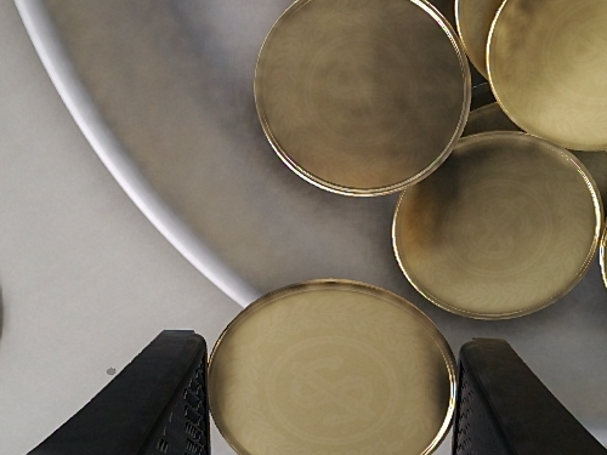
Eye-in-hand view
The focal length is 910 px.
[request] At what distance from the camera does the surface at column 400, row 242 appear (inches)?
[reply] The depth is 5.9 inches.
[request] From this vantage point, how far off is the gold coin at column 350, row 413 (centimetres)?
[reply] 12.3 centimetres, roughly.
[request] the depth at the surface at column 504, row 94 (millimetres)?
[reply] About 138 millimetres.
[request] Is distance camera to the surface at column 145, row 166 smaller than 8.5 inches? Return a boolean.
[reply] true
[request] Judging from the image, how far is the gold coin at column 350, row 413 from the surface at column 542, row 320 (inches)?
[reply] It comes to 2.0 inches.
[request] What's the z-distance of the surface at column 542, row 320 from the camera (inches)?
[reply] Roughly 6.3 inches from the viewpoint.
